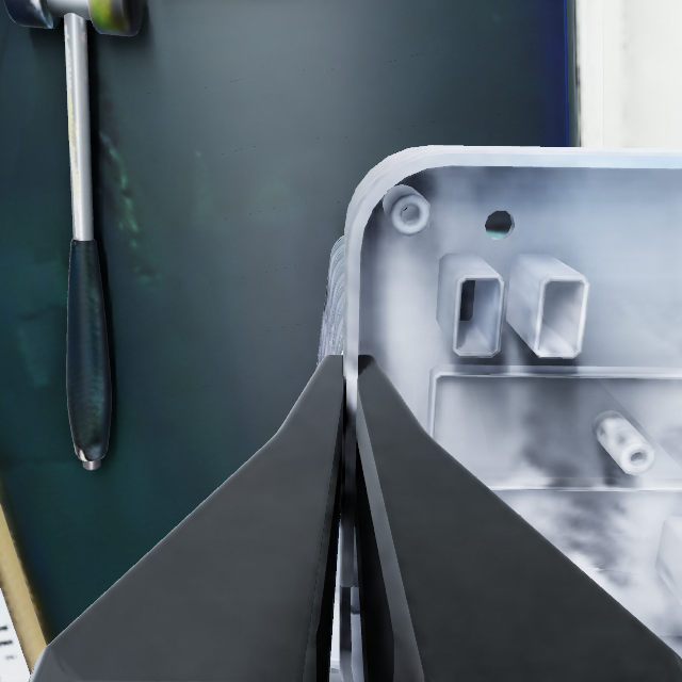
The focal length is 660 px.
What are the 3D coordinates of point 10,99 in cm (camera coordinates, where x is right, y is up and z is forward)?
(-17.0, 12.4, 34.1)

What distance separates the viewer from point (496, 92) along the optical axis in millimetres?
339

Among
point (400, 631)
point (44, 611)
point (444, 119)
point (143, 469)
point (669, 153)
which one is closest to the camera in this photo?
point (400, 631)

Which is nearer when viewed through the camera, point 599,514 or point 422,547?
point 422,547

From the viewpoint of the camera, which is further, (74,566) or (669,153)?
(74,566)

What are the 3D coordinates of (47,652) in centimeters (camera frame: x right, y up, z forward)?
(-2.1, -2.2, 4.8)

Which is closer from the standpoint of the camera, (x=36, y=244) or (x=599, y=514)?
(x=599, y=514)

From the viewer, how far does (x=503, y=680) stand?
4.5 cm

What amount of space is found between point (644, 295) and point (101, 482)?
0.365 m

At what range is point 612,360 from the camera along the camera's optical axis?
5.01 inches

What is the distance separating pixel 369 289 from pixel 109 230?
0.277 m

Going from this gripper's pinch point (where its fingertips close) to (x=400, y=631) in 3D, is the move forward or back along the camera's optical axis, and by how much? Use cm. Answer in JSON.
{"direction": "back", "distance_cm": 6.2}

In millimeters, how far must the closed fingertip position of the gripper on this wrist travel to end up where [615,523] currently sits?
66

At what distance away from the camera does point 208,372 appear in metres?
0.388

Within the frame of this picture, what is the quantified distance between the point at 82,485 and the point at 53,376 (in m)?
0.073

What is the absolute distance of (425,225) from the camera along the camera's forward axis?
0.104m

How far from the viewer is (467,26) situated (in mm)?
329

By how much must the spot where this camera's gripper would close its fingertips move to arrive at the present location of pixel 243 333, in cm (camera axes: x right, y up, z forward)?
(-5.7, 1.2, 25.9)

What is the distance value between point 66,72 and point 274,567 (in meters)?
0.329

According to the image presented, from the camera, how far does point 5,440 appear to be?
1.319 ft

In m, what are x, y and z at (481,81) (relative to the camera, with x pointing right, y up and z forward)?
(0.071, 0.132, 0.337)

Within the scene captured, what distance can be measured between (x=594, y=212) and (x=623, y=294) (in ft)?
0.055

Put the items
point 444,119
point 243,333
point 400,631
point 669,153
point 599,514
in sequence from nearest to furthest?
point 400,631
point 669,153
point 599,514
point 444,119
point 243,333

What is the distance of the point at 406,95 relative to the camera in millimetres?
339

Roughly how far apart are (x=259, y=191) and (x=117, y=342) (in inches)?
4.74

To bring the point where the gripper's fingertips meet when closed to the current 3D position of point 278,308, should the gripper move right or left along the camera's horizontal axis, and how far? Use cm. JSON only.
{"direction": "left", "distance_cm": 3.7}

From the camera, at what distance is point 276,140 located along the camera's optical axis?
1.137 ft
